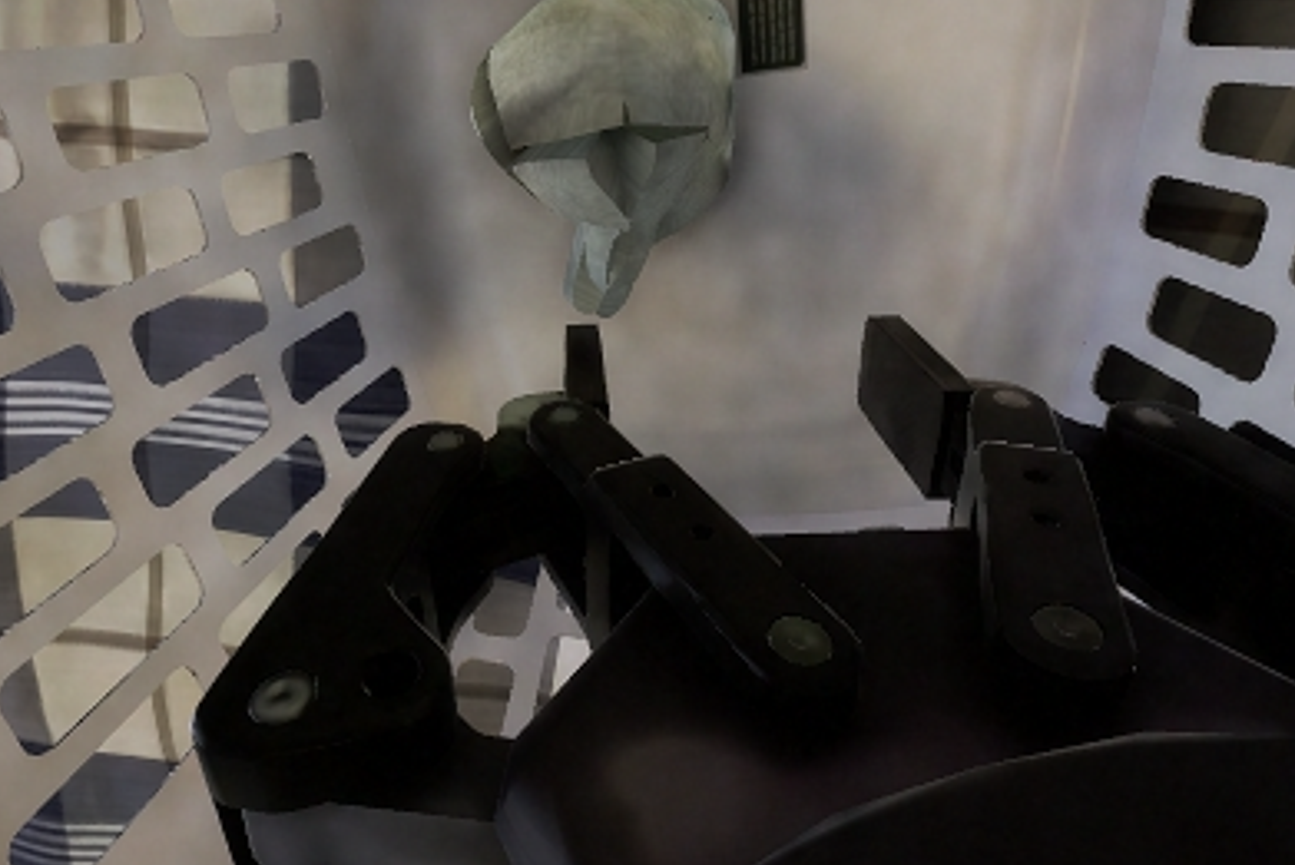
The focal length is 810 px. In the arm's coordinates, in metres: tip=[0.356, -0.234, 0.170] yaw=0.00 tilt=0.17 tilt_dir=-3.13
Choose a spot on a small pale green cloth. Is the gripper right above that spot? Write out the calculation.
Small pale green cloth: at (640, 157)
Where the gripper would land: (719, 187)
Offset right in the image ≈ -0.028 m
Offset up in the image ≈ 0.023 m
Image right, in the arm's axes = (cos(yaw), sin(yaw)) = (cos(0.00), sin(0.00)) = (1.000, 0.000)
Image up, in the arm's axes = (-sin(yaw), cos(yaw)) = (0.000, 1.000)
Move = offset right × image right + offset up × image up = -0.028 × (1.000, 0.000) + 0.023 × (0.000, 1.000) = (-0.028, 0.023) m
New position = tip + move = (0.356, -0.234) + (-0.028, 0.023) = (0.328, -0.211) m
Length of the move = √((-0.028)² + 0.023²) = 0.036 m
Lined up (within 0.02 m)? 0.036 ≥ 0.02, so no
